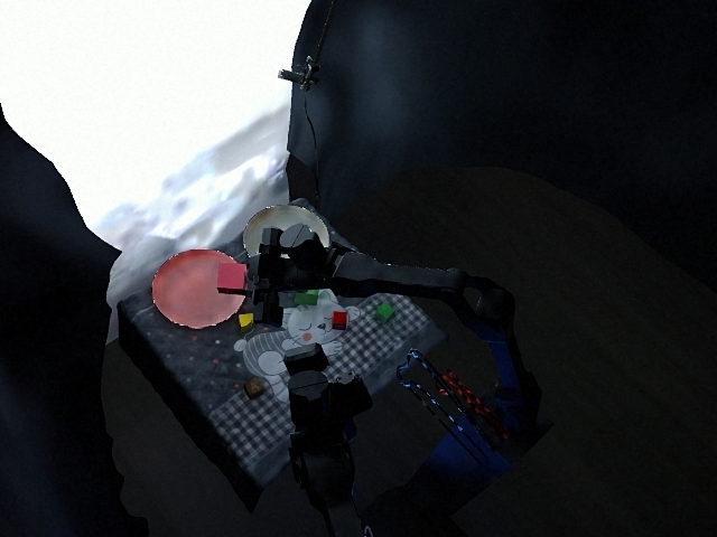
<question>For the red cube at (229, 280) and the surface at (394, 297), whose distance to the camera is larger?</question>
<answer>The surface at (394, 297)</answer>
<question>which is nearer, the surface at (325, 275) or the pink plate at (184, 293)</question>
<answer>The surface at (325, 275)</answer>
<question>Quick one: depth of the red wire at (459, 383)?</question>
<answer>96 cm</answer>
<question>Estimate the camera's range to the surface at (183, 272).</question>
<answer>138 cm</answer>
